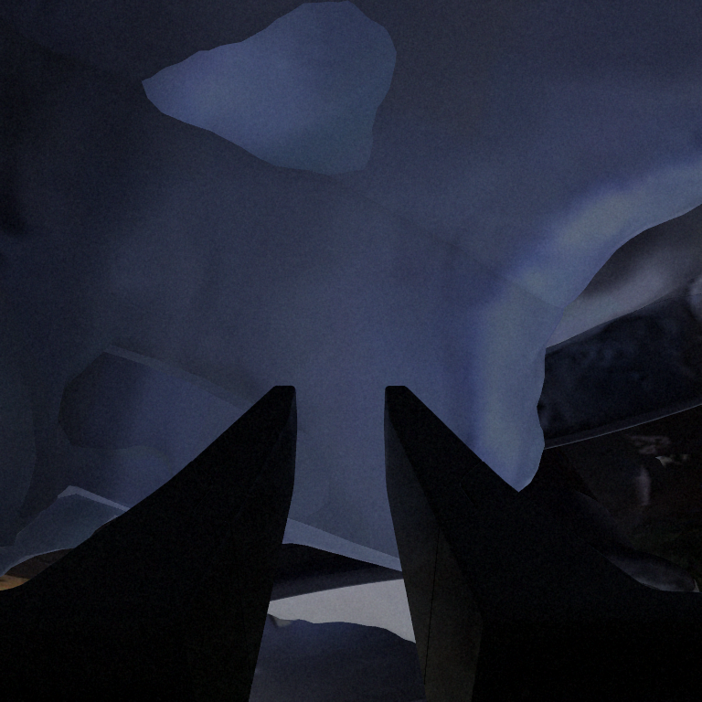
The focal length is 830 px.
- How far is point 645,5 from the end of the gripper fingers?
- 11 centimetres
- How far is point 136,329 beyond where the jaws currently end, along the gripper axis?
- 5 centimetres
- Does the extended centerline of the gripper come within 4 centimetres of point 579,164?
- nope
- Point 136,329 right of the gripper?
- nope
